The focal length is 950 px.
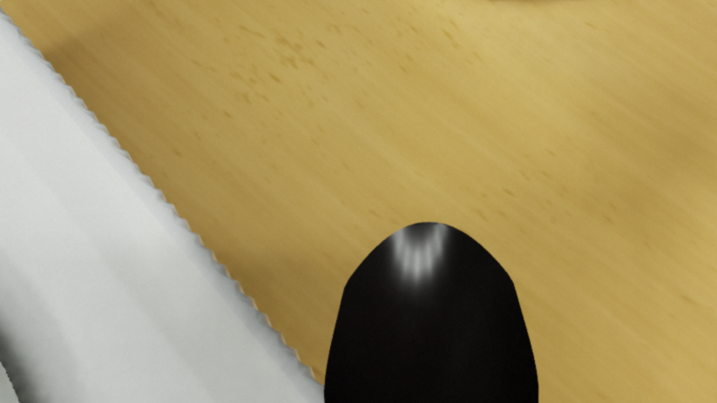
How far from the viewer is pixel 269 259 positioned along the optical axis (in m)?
0.428

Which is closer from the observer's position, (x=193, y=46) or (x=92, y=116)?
(x=92, y=116)

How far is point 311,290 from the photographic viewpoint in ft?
1.377

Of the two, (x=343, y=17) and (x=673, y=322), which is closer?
(x=673, y=322)

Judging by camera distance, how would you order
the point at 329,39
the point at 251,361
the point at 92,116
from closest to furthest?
the point at 251,361 → the point at 92,116 → the point at 329,39

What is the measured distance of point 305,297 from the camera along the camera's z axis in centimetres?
41.8

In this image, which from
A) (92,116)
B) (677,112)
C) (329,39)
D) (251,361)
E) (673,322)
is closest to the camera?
(251,361)

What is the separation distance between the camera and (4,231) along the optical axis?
0.260 m

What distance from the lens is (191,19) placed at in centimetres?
50.3

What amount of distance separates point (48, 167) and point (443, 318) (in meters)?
0.136

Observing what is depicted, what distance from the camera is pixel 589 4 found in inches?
19.58

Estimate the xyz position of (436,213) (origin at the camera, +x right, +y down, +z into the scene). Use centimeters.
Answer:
(3.6, 0.6, 43.7)

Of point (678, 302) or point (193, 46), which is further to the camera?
point (193, 46)

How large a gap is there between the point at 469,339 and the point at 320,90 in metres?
0.311

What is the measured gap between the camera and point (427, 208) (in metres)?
0.438

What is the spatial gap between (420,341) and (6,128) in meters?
0.152

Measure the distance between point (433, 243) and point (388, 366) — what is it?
0.082ft

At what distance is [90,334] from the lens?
0.798 ft

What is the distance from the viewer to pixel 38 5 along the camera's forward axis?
51.2 centimetres

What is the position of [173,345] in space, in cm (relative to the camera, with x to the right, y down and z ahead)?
(-4.5, 3.6, 23.7)

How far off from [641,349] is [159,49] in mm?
279

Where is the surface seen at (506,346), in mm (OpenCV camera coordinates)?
(27, 27, 173)

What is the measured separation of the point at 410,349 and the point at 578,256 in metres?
0.259
